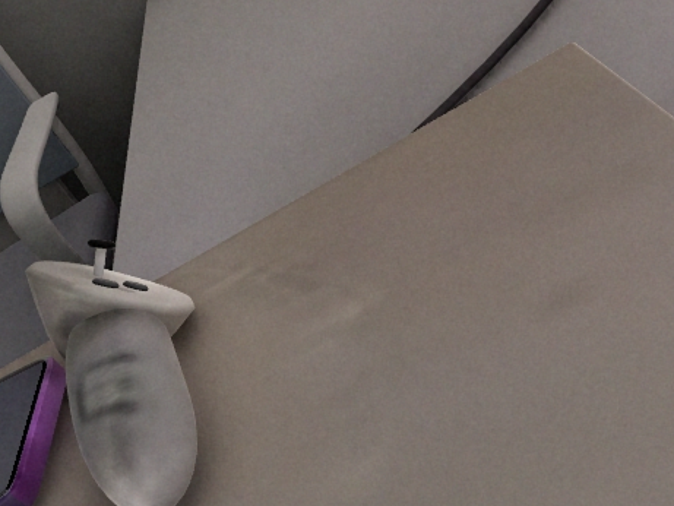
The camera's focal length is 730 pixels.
**Is point (572, 338) further back in the scene than point (503, 0)? (Y/N)**
N

**Is the gap between the camera and point (202, 446) smaller than 10 centimeters? (Y/N)**
N

**Work out how far point (3, 151) is from point (572, 338). Round it.**
They're about 121 centimeters apart.

**From this vantage point, how far off is point (601, 493)? Round it.**
The depth is 18 centimeters.

**Quick one: depth of point (260, 414)? Round it.**
24 centimeters from the camera.

